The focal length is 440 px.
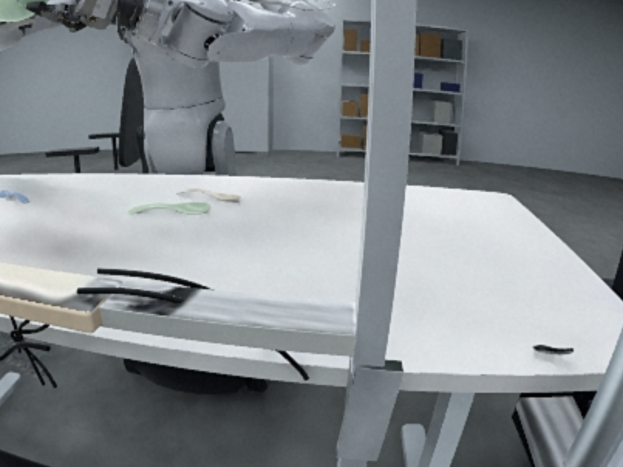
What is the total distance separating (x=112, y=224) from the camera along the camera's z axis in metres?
0.71

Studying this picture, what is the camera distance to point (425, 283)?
537mm

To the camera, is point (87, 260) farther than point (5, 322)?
Yes

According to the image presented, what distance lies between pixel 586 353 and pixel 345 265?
324 mm

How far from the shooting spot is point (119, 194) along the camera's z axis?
2.953ft

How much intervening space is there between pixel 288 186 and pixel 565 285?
62.9 centimetres

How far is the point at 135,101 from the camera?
195.7 cm

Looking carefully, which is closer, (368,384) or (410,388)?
(368,384)

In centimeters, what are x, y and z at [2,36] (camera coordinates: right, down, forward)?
(-73.1, -47.8, 79.1)

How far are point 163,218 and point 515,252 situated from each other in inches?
23.51

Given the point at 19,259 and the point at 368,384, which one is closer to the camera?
the point at 368,384

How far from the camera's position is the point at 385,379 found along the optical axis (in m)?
0.29

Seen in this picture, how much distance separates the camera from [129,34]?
97.0 cm

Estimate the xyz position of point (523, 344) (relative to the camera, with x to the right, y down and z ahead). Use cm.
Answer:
(21.9, 11.2, 40.7)

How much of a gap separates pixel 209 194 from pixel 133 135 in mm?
1437

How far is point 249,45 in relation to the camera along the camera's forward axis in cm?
62.9

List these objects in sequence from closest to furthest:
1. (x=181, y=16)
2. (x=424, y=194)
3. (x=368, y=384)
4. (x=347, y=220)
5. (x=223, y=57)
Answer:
(x=368, y=384)
(x=181, y=16)
(x=223, y=57)
(x=347, y=220)
(x=424, y=194)

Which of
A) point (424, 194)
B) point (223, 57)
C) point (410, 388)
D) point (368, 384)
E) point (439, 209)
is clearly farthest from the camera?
point (424, 194)

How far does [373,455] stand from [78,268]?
450mm

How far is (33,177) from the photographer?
1082 mm

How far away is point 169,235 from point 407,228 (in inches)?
15.52

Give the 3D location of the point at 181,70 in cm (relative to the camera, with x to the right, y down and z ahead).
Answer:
(-32.2, -41.1, 101.6)

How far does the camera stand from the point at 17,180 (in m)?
1.05
